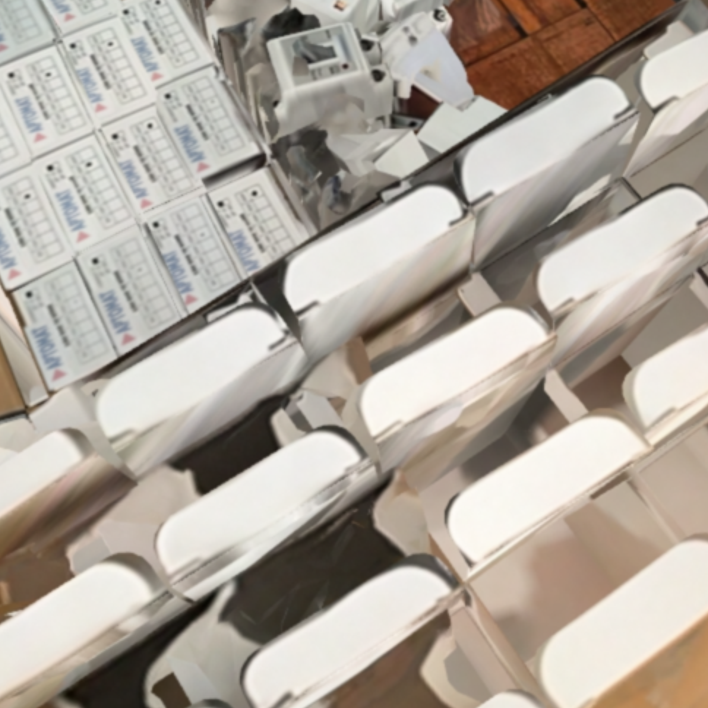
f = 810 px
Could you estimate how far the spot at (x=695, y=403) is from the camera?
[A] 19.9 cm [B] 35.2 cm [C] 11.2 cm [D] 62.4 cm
A
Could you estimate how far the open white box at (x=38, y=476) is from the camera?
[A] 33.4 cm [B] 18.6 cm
B
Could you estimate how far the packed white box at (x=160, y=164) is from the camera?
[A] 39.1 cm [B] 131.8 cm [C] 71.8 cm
A
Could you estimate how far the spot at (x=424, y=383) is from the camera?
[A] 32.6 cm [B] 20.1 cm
B
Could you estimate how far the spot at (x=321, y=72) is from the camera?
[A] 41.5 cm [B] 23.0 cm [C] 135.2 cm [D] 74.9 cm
A
